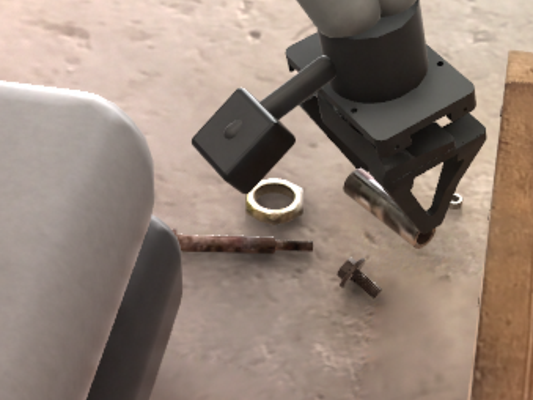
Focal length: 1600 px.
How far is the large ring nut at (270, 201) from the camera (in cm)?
99.3
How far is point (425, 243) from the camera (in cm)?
94.5
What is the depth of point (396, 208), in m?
0.943
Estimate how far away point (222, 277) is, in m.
0.943
